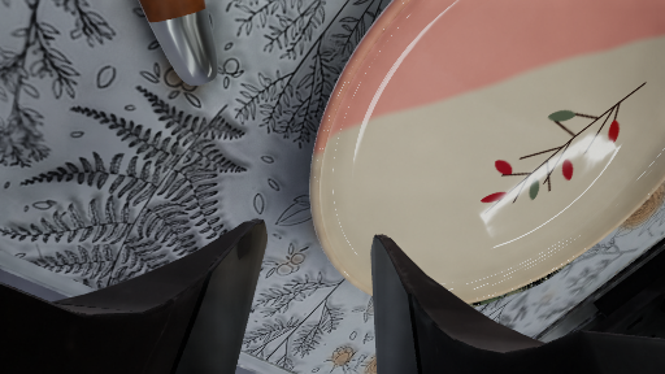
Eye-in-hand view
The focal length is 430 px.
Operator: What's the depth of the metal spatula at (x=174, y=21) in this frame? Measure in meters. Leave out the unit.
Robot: 0.160
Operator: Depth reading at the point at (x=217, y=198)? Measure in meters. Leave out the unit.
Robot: 0.220
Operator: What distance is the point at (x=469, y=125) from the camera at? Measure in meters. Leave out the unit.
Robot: 0.194
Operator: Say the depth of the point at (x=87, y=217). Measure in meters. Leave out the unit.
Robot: 0.208
